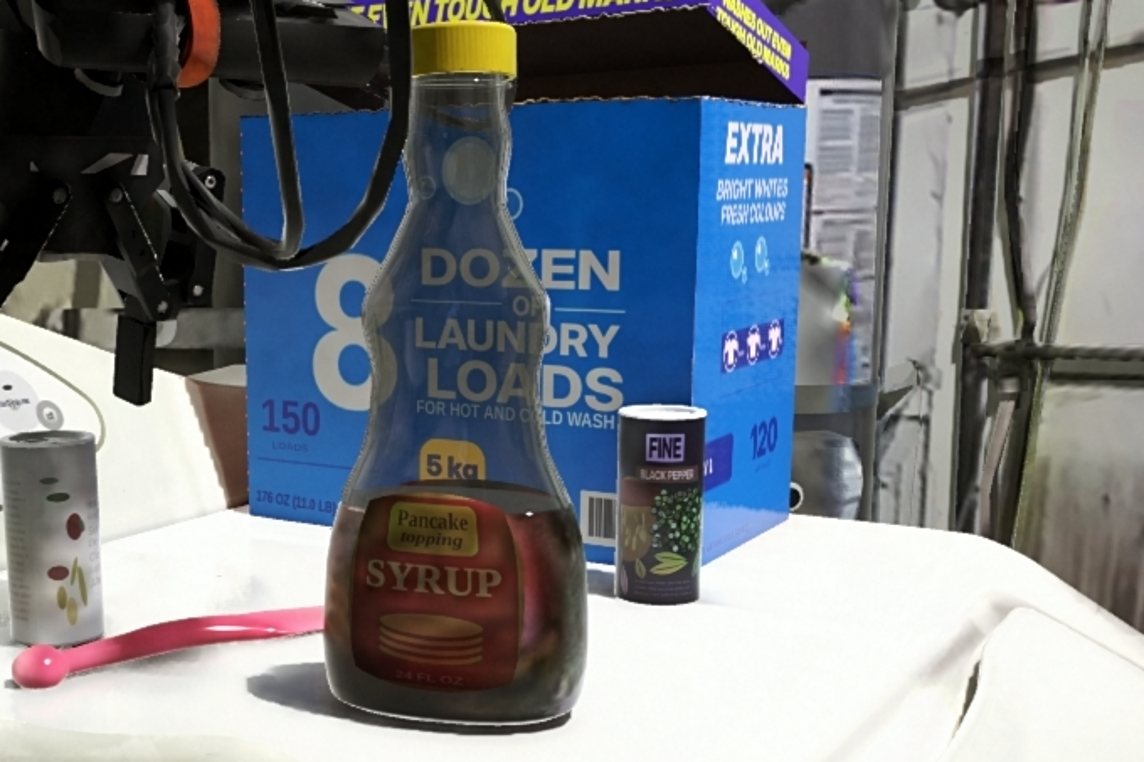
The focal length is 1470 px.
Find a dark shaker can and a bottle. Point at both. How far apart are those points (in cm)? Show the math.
Dark shaker can: at (655, 522), depth ≈ 68.7 cm
Bottle: at (460, 515), depth ≈ 51.3 cm
Difference in the image plane ≈ 10.3 cm
Depth difference = 68.7 - 51.3 = 17.4 cm
Distance = sqrt(difference in the image plane^2 + depth difference^2) = sqrt(10.3^2 + 17.4^2) = 20.2 cm
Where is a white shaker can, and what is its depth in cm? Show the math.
Pixel: (69, 614)
Edge pixels: (46, 430), (59, 647)
Span in the image = sqrt((59 - 46)^2 + (647 - 430)^2) = 217 px
True span ≈ 9.6 cm
Distance = focal length * true span / span in the image = 1470 * 9.6 / 217 = 65.0 cm
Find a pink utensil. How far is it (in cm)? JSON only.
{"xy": [56, 666], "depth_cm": 57.8}
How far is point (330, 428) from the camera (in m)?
0.86
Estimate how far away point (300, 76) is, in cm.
53.4
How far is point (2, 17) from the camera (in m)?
0.54
